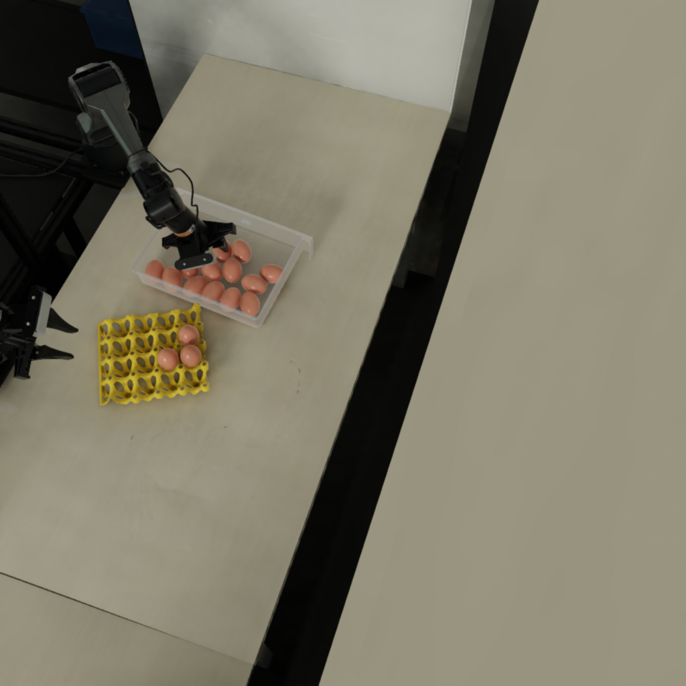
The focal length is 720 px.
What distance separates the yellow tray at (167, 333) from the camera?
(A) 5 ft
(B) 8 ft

(A)

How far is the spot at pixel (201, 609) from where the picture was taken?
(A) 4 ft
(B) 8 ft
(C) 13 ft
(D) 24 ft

(A)

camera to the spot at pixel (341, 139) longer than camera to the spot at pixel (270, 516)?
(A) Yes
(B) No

(A)

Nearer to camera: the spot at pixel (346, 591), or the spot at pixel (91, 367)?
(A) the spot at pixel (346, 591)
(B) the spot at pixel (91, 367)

(B)

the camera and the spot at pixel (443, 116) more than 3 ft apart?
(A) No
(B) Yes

(B)

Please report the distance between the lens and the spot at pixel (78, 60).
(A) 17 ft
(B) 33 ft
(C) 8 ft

(C)

